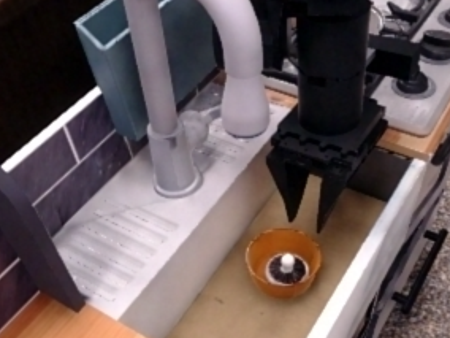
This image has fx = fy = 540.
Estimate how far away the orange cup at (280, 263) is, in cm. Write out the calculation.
Real size ≈ 8.0 cm
Endpoints: (257, 287), (308, 236)
Apparent size = √((308 - 257)² + (287 - 236)²) = 72 px
Depth = focal length · real size / apparent size = 540 · 8.0 / 72 = 60.0 cm
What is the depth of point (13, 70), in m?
0.587
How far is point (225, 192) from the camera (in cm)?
55.3
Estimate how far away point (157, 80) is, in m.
0.455
